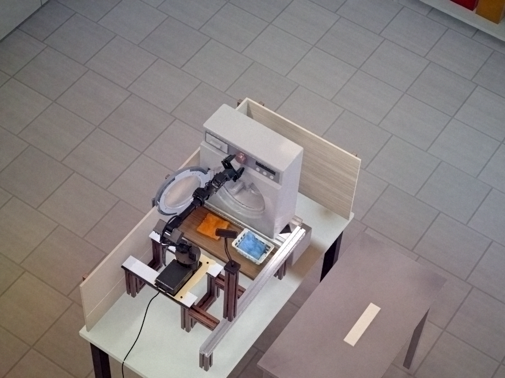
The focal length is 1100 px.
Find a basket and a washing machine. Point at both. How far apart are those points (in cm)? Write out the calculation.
Basket: at (265, 241), depth ~ 441.8 cm
Washing machine: at (273, 150), depth ~ 415.9 cm
Offset across the image ~ 36.0 cm
Depth offset = 441.8 - 415.9 = 25.9 cm
Straight-line distance = sqrt(offset across the image**2 + depth offset**2) = sqrt(36.0**2 + 25.9**2) = 44.3 cm
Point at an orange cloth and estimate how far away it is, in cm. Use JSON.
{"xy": [209, 223], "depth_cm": 450.5}
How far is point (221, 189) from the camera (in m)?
4.473
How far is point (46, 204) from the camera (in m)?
5.615
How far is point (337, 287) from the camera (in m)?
4.520
